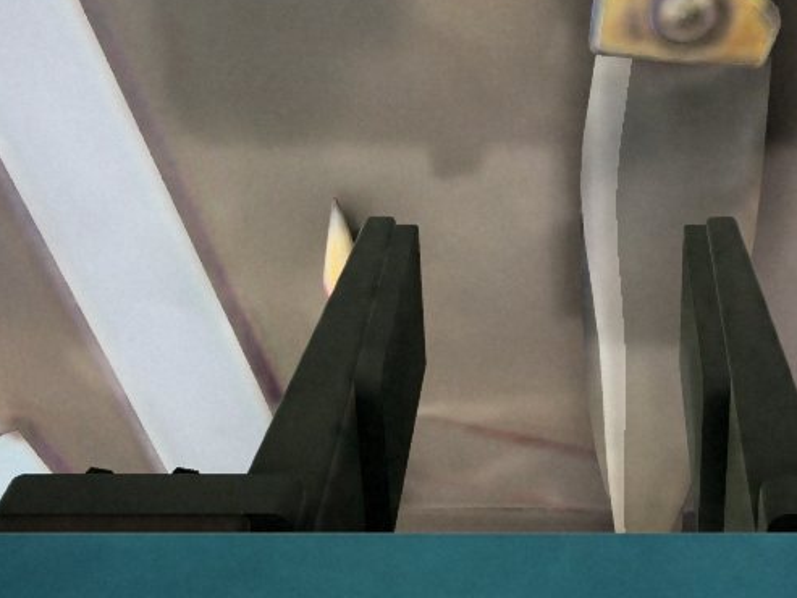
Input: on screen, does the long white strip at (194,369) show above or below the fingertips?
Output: Below.
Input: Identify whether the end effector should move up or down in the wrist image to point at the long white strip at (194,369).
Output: down
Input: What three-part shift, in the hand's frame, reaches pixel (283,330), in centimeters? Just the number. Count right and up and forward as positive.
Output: [-4.9, -3.4, 4.9]
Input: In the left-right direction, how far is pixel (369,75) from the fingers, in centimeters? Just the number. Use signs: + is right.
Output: -3.0
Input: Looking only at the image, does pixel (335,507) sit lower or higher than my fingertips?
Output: Lower.
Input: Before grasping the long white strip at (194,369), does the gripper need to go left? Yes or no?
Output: Yes.
